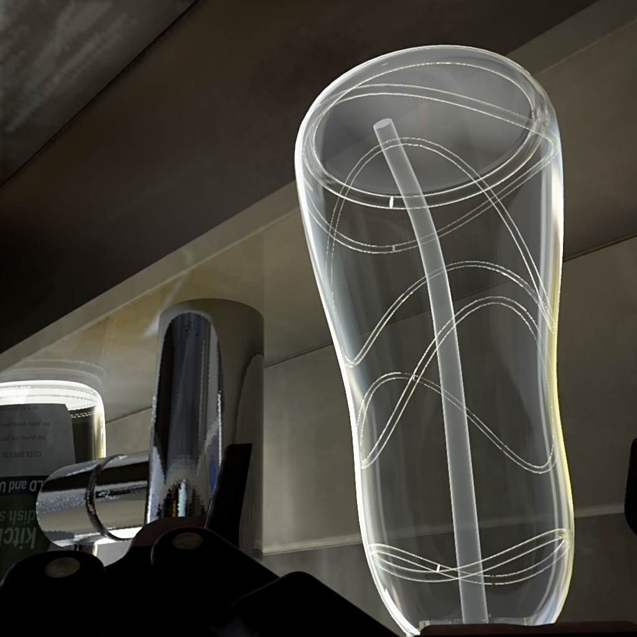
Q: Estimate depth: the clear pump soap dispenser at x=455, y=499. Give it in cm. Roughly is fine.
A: 14 cm.
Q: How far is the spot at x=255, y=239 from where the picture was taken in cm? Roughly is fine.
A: 26 cm.
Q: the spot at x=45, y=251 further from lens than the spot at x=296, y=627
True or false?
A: True.
